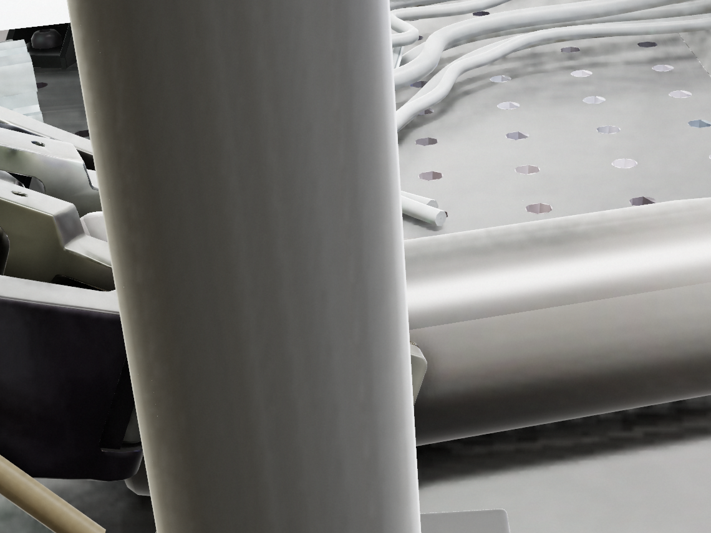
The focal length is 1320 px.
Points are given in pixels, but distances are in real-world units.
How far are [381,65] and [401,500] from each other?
1.89 inches

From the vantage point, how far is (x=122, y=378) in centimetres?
19.2

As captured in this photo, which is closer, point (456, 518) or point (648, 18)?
point (456, 518)

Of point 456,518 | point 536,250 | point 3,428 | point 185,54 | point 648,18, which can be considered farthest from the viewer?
point 648,18

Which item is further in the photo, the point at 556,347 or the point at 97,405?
the point at 556,347

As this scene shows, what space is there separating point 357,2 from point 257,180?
0.059ft

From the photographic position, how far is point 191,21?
111mm

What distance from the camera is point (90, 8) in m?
0.12

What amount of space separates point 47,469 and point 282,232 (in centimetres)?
8.7

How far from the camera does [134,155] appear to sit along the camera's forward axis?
0.12m

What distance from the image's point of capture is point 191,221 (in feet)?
0.39

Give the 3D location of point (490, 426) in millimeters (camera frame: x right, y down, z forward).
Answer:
(25, 30, 245)

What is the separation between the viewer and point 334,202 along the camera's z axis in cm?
12.1

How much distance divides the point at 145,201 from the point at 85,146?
0.17m

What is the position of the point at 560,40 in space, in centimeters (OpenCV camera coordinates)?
(6.5, -7.2, 42.0)

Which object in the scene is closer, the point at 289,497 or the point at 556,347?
the point at 289,497

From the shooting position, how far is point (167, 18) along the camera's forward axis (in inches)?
4.38

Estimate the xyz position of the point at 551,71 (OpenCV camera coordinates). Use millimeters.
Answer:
(62, -62, 418)

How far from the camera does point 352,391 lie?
13.0 centimetres

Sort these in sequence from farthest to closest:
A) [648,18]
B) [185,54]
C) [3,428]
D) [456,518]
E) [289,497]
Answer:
[648,18] → [456,518] → [3,428] → [289,497] → [185,54]

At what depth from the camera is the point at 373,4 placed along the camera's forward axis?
119mm

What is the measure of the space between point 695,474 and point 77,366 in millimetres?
120
